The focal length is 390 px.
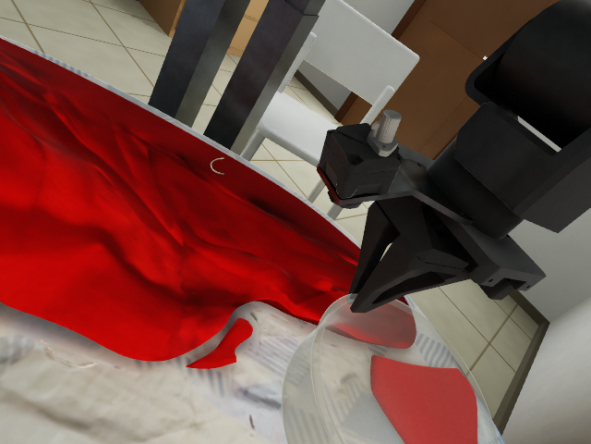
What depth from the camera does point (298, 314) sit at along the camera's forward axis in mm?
326

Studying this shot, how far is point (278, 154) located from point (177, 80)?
1.669 meters

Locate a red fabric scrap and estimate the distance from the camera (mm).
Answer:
[218,357], 259 mm

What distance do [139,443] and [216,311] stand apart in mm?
98

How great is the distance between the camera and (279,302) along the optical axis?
336 mm

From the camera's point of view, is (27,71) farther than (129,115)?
No

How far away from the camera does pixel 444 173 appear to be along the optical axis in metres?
0.207

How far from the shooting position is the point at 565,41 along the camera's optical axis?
0.563ft

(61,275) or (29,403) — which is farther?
(61,275)

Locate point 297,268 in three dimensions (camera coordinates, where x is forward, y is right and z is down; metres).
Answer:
(0.358, 0.002, 0.043)

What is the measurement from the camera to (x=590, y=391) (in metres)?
1.244

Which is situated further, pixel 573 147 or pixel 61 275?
pixel 61 275

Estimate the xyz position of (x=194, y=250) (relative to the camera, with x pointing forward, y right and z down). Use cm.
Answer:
(31.4, -8.1, 2.3)

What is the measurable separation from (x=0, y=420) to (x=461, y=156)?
254 mm

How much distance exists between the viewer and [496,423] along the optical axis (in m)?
1.501

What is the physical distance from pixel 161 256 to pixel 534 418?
5.160ft

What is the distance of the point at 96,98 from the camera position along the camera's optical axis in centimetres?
38.2

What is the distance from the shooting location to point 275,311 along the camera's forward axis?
1.075ft
